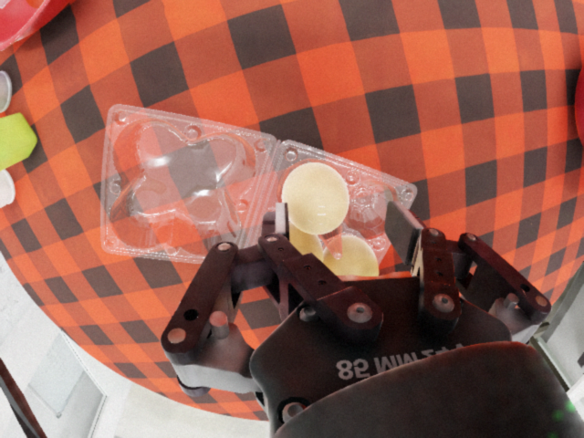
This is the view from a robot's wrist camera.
Point (x=297, y=357) and the egg near (x=311, y=211): how much farther off is the second one in centimeters?
9.2
How far into the scene is point (x=557, y=205), counting from the camera in centimeters?
24.4
Range to point (x=350, y=34) in centimeters?
17.2
How far is point (x=448, y=271) from where the picture was taken in centimeters?
9.0
How far is it from point (x=301, y=284) over to the egg near (x=311, y=211) in centimeters?
7.8
